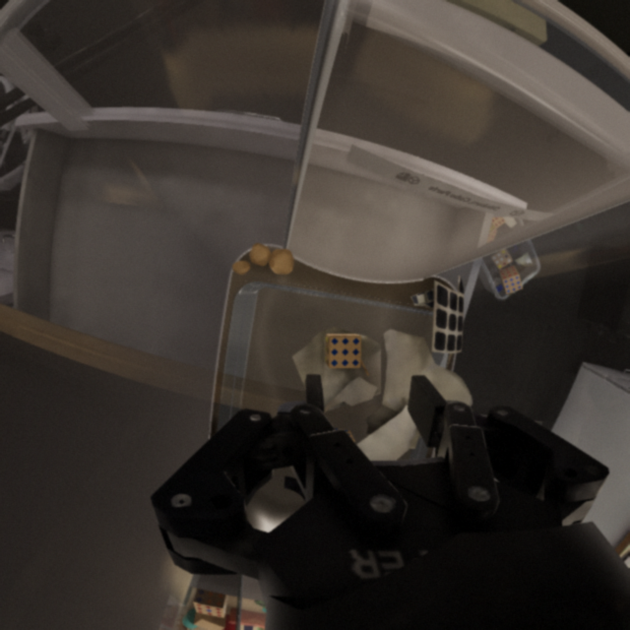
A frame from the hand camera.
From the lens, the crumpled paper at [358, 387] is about 0.308 m away.
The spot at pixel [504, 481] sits 0.104 m from the camera.
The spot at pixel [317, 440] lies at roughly 0.092 m from the camera.
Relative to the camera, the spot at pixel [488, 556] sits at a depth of 0.030 m.
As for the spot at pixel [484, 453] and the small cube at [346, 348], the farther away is the small cube at [346, 348].
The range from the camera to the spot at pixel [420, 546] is 0.057 m.
